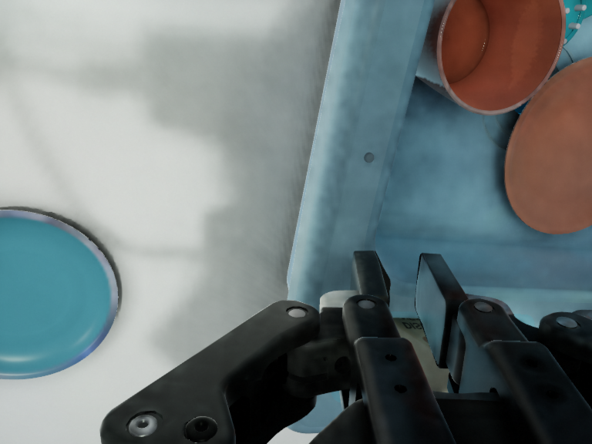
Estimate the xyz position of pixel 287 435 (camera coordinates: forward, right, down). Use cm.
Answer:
(35.6, -0.6, 15.4)

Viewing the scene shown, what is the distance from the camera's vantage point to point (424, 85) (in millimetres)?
242

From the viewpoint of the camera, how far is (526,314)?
235 mm

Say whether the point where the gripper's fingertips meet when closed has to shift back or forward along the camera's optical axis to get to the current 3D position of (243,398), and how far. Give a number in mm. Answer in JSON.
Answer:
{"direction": "back", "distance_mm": 67}

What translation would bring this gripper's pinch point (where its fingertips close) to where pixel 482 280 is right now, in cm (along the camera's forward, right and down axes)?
(5.9, 5.2, 0.8)

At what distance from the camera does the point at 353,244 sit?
194 millimetres

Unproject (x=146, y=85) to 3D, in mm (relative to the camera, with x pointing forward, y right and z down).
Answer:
(246, -75, -68)

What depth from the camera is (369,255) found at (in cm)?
16.2

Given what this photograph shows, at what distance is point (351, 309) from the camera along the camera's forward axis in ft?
0.40

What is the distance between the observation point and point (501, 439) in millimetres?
86

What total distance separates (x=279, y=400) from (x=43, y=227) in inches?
7.21

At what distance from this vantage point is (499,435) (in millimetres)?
87

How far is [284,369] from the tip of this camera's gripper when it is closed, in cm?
6.4

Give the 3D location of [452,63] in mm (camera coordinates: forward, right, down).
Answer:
(239, 76, -77)

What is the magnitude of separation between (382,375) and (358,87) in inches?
4.33

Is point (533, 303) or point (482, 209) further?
point (482, 209)

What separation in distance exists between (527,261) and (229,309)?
0.569 feet

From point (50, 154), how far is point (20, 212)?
0.104 ft

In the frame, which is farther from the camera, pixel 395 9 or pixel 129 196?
pixel 129 196

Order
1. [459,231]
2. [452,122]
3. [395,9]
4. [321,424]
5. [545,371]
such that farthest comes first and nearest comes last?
1. [459,231]
2. [452,122]
3. [321,424]
4. [395,9]
5. [545,371]

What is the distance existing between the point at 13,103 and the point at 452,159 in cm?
22.0

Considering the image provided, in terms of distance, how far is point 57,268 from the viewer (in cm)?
26.3

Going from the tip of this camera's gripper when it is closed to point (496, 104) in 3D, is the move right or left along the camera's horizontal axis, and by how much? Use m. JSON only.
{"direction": "right", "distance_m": 0.053}

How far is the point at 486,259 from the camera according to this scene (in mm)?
256

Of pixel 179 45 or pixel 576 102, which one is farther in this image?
pixel 576 102

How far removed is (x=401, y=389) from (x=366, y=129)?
0.11 m

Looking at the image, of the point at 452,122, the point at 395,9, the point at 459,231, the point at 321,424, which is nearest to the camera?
the point at 395,9
